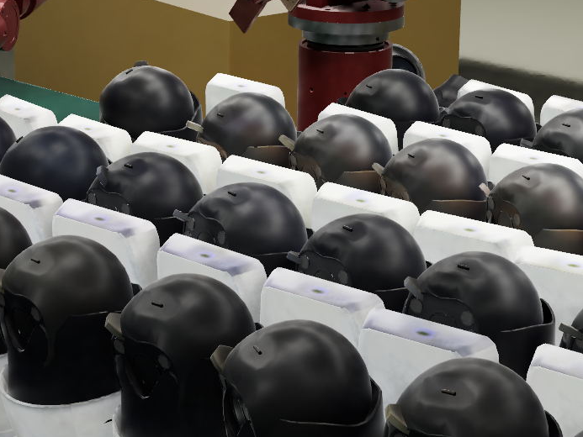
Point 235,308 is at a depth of 1.29 m.
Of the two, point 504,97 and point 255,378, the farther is point 504,97.
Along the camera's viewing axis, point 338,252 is 1.41 m out.
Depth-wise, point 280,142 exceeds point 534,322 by 0.53 m.
